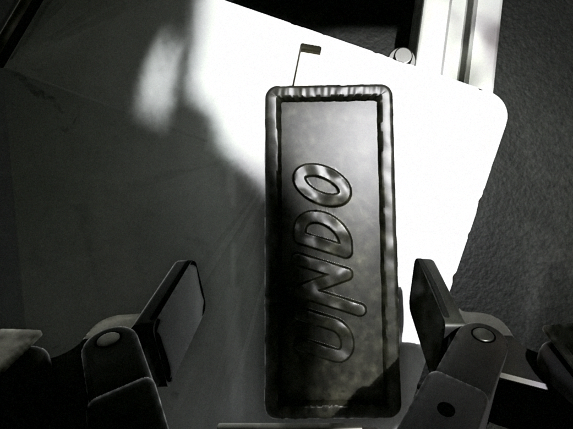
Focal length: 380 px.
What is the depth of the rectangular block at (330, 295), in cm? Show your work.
Physical span ≈ 12.3 cm
Opposite edges: (327, 84), (333, 418)
Span in pixels = √((333 - 327)² + (418 - 84)²) = 334 px
Distance from the camera = focal length · physical span / span in pixels = 380 · 12.3 / 334 = 14.0 cm
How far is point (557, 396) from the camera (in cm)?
8.4
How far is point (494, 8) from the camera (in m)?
0.189
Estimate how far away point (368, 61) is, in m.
0.176
